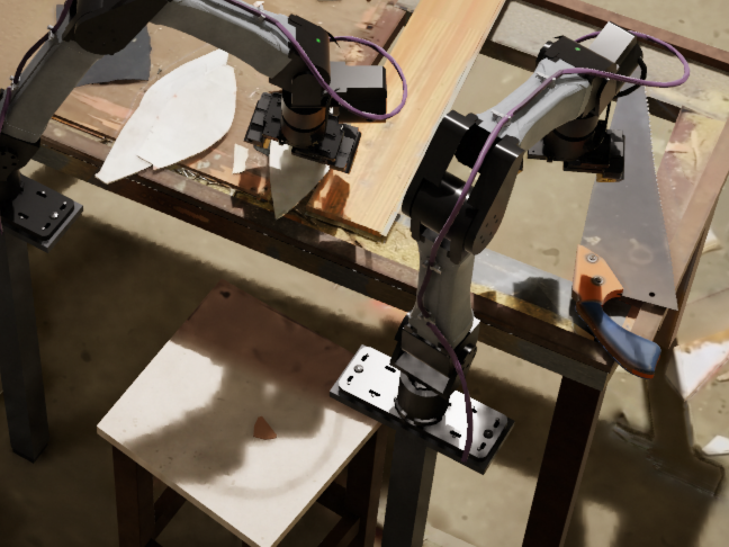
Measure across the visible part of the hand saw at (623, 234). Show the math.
Physical size ~ 11.1 cm
Endpoints: (581, 240), (665, 230)
Apparent size = sqrt((665 - 581)**2 + (240 - 230)**2) = 85 px
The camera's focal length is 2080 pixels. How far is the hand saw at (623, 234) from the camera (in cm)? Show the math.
Distance from the camera = focal length * physical size / apparent size = 2080 * 11.1 / 85 = 271.6 cm
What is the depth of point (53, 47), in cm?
243.8
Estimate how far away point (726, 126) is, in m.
2.783
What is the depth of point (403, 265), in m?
2.623
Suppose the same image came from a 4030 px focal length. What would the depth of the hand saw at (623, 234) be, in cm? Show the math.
Distance from the camera = focal length * physical size / apparent size = 4030 * 11.1 / 85 = 526.3 cm
